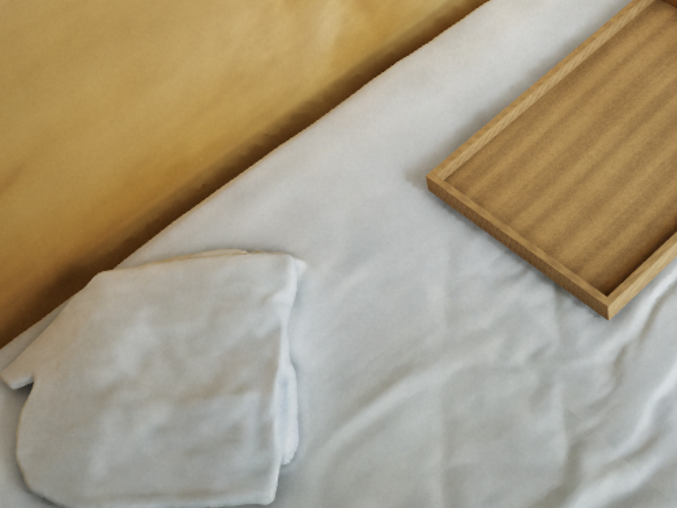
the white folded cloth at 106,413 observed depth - 129 cm
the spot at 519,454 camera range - 122 cm
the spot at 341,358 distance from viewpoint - 132 cm
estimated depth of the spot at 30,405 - 133 cm
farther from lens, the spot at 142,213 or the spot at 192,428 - the spot at 142,213
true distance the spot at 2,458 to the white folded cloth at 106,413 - 13 cm
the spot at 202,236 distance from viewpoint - 144 cm
